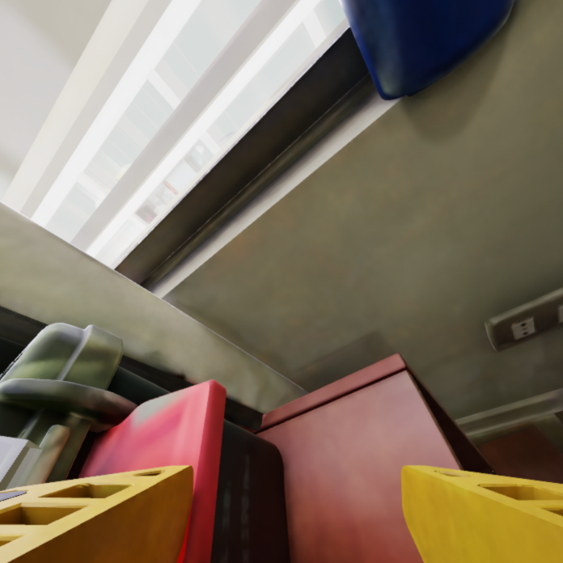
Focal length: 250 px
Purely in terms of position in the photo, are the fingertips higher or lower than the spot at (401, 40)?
lower

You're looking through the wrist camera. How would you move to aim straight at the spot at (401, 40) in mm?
63 mm to the right; 197 mm up

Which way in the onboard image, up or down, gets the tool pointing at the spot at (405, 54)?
up

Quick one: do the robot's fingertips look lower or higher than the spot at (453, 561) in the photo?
higher

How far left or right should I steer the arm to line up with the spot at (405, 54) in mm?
67 mm to the right

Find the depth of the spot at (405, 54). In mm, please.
~140 mm

